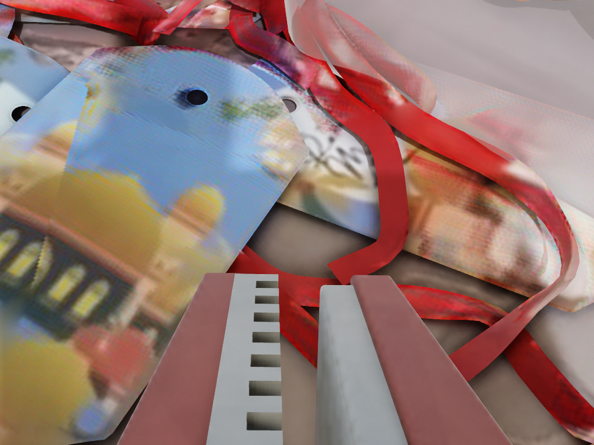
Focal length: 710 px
Input: between the surface at (124, 236) and the surface at (267, 8) which is further from camera
Use a full sentence.
Output: Out of the surface at (124, 236) and the surface at (267, 8), the one further from the camera is the surface at (267, 8).
Input: Tell me the distance between the surface at (282, 393) and the surface at (451, 320). Use a full sentence.
Output: Measured in 3D, the distance from the surface at (282, 393) to the surface at (451, 320) is 3.7 centimetres.
Input: How far back from the lens is the surface at (282, 393)? Use a full sentence.
Output: Relative to the camera, the surface at (282, 393) sits at a depth of 13.1 centimetres.
Input: Estimate the distance from the camera to the surface at (133, 82). Use a full sentence.
Output: From the viewpoint of this photo, the surface at (133, 82) is 16.6 centimetres away.
Input: The surface at (451, 320) is how far from the camera? Use a full sentence.
Output: The z-distance from the camera to the surface at (451, 320) is 14.1 centimetres.
Input: How far does the camera sit from the surface at (254, 145)? Use a full sentence.
Output: The distance from the camera to the surface at (254, 145) is 16.0 centimetres.
